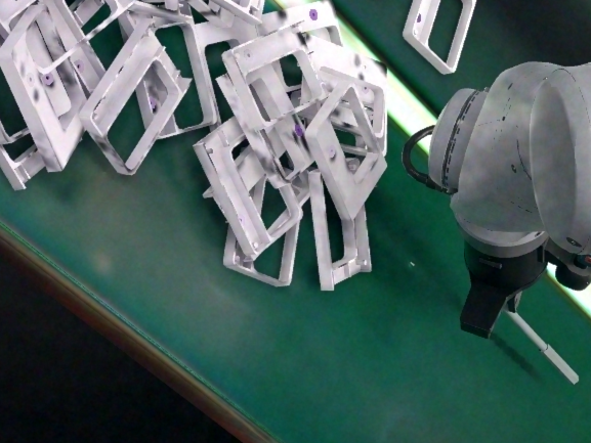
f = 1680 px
If I'm looking through this camera, how far away is point column 340, row 256? About 1.38 m
How much distance lies between point column 8, row 187 and point column 227, row 283, point to point? About 0.21 m
Depth reading at point column 486, row 65? About 1.55 m
Range to point column 203, row 404? About 1.27 m
What distance separates point column 340, row 256 from point column 156, row 89? About 0.23 m
closer one? point column 8, row 187 / point column 551, row 117 Point column 551, row 117
Tell me the distance between point column 203, row 404 and point column 486, row 65. About 0.46 m
Quick one: depth of point column 227, row 283? About 1.28 m
